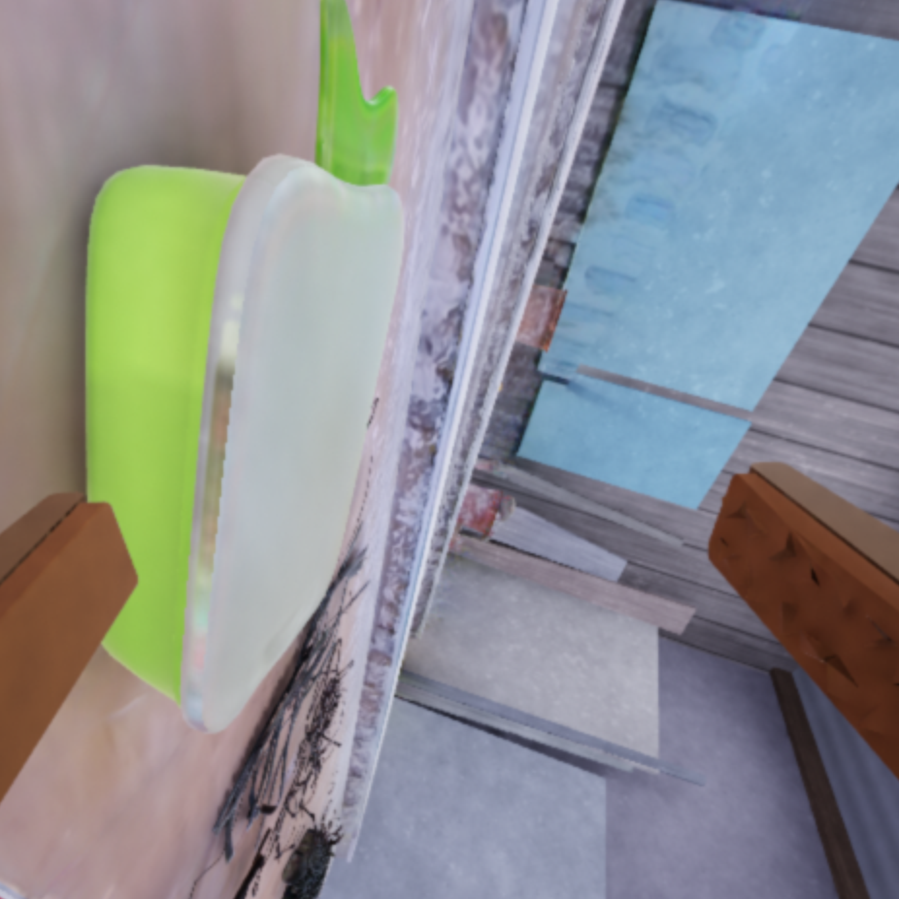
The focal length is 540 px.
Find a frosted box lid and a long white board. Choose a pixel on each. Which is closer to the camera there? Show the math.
Frosted box lid: pixel (270, 445), depth ≈ 13.9 cm
Long white board: pixel (507, 162), depth ≈ 41.6 cm
Depths: 13.9 < 41.6
Answer: frosted box lid
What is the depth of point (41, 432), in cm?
13.7
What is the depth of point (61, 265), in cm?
12.7
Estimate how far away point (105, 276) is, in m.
0.129
